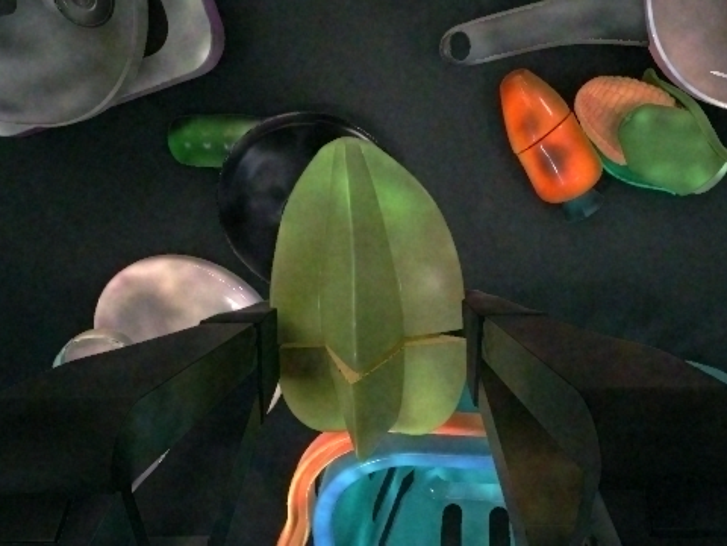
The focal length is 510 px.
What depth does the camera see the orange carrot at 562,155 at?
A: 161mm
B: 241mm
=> B
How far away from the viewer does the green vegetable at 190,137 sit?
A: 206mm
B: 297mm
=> B
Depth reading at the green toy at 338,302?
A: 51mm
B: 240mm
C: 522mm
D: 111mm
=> D
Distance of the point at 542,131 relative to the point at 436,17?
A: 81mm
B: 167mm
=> A
